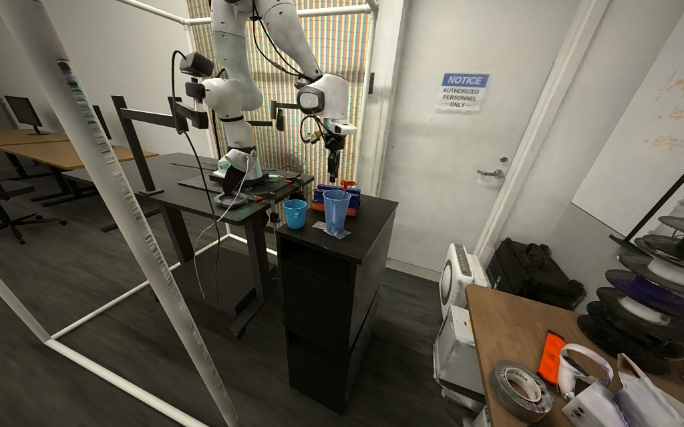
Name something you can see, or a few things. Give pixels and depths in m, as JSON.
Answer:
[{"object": "blue cup", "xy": [330, 197], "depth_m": 0.726}, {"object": "grey tape roll", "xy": [499, 371], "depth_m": 0.550}, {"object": "plastic bag", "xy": [646, 407], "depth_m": 0.469}, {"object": "filament spool", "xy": [642, 290], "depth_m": 0.620}]

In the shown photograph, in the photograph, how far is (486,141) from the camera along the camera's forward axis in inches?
58.35

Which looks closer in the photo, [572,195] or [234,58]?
[234,58]

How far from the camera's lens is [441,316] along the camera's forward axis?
1.593 metres

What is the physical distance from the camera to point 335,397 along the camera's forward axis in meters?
0.990

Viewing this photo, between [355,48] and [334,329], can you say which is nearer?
[334,329]

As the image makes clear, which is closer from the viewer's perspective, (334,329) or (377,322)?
(334,329)

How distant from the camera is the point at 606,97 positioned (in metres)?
1.117

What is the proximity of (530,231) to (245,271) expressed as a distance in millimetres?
2021

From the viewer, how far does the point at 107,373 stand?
43.54 inches

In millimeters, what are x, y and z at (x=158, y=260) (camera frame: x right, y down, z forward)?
(-320, 82, 369)

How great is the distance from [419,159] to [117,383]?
2.265 m

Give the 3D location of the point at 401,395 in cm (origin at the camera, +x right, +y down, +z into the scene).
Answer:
(31.6, 97.6, 113.2)

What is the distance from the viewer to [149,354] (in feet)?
4.049

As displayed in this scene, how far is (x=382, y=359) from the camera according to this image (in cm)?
129.3

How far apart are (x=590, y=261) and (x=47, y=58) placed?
1.885m

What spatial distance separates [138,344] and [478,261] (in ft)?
7.451

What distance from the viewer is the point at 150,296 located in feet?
5.209
